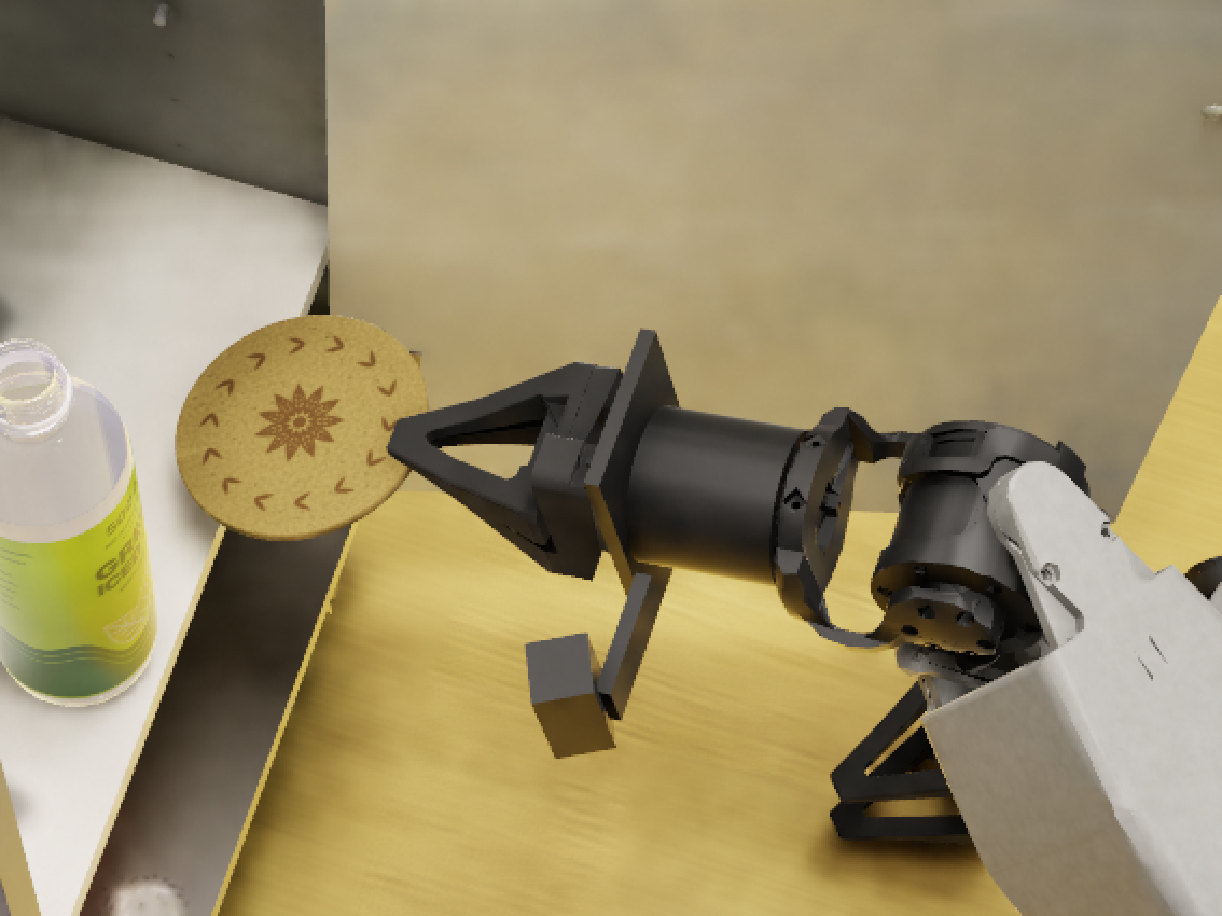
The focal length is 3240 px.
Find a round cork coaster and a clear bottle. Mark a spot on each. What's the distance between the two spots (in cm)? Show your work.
Round cork coaster: at (255, 408), depth ≈ 121.7 cm
Clear bottle: at (87, 557), depth ≈ 109.5 cm
Gap across the image ≈ 7.1 cm
Depth gap = 121.7 − 109.5 = 12.2 cm
Total distance = √(gap across the image² + depth gap²) = √(7.1² + 12.2²) = 14.1 cm
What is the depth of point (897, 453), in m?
1.167
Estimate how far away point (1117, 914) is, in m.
1.090
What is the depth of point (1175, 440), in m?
1.645
